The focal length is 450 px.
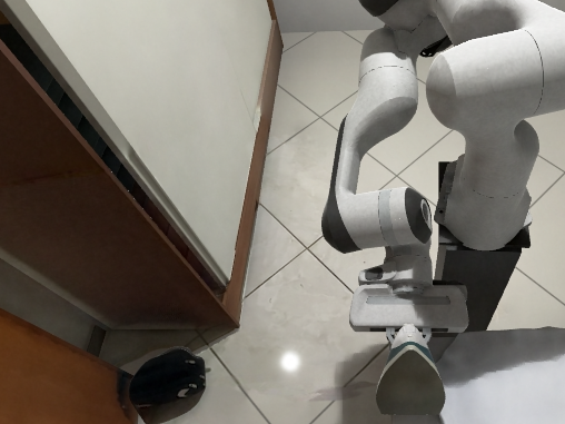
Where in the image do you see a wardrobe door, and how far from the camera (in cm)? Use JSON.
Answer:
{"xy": [129, 25], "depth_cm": 124.4}

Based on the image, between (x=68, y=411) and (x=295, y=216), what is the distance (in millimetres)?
1160

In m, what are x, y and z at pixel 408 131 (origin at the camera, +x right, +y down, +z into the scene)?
(0.679, -0.418, 2.308)

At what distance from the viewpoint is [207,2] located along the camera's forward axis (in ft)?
5.721

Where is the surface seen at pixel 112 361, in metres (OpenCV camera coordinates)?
(-0.660, 0.613, 1.928)

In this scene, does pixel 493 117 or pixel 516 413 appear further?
pixel 516 413

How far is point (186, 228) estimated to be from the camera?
147.1 centimetres

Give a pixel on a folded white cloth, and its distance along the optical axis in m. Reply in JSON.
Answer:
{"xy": [522, 378], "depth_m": 0.688}

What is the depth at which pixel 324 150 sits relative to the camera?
7.702 feet

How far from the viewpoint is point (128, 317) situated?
6.139 feet

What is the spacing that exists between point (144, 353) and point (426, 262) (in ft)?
4.934

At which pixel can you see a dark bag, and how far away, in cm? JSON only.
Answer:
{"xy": [178, 388], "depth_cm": 164.4}

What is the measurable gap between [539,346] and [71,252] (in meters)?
1.286

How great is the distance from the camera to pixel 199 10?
1.672m

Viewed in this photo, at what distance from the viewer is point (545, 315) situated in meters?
1.616

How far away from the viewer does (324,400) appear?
64.63 inches

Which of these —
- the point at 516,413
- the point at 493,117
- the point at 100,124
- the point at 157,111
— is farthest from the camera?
the point at 157,111

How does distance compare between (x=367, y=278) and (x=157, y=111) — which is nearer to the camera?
(x=367, y=278)

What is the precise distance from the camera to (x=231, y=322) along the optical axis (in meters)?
1.823

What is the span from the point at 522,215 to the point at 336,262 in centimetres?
125.8
